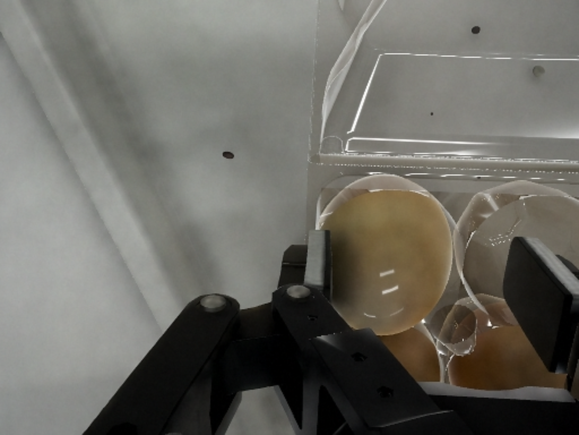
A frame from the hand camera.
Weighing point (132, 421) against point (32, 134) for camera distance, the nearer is point (132, 421).
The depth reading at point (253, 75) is 19.5cm.
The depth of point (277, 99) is 19.8cm.
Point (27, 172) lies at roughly 21.8cm from the camera.
